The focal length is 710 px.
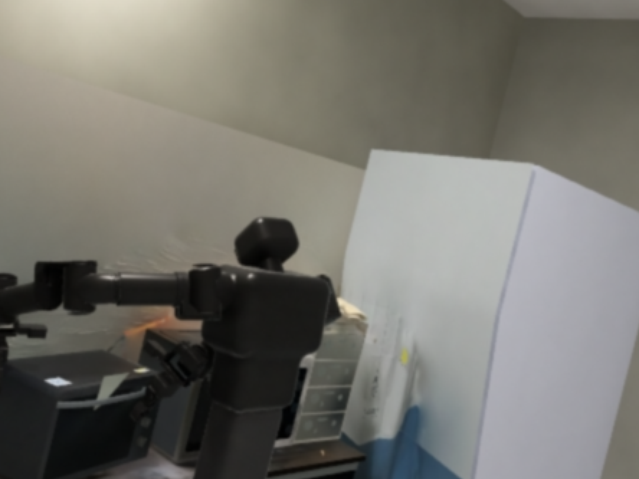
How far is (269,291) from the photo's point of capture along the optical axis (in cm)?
190.9

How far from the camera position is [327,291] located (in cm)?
207.7

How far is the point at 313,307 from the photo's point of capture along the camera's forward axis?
204.0cm

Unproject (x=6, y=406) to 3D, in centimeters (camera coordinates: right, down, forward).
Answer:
(-83.9, 44.8, 199.3)

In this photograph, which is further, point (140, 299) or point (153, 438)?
point (153, 438)

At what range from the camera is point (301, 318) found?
6.601 feet

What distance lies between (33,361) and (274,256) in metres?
0.747

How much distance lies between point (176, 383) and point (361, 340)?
3.131 ft

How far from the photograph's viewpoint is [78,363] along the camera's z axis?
7.154ft

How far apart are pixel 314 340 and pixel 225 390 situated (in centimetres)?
28.7

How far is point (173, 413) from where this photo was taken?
2.357 m

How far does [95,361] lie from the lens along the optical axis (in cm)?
223.3

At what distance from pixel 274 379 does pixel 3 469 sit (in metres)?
0.749

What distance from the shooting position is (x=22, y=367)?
203.1 cm

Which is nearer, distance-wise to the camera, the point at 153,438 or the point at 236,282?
the point at 236,282

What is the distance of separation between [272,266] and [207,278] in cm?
23.3

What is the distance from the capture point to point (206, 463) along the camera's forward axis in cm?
201.1

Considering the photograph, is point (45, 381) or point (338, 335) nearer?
point (45, 381)

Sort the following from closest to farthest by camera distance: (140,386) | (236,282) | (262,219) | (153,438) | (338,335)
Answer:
(236,282) → (262,219) → (140,386) → (153,438) → (338,335)

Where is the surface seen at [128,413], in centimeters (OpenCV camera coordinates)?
(-56.0, 51.3, 215.9)

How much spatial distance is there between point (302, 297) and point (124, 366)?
0.650 metres

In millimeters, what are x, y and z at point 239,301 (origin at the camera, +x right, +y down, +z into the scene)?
(-208, 162, 1887)

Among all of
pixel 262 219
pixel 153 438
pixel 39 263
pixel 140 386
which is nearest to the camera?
pixel 39 263
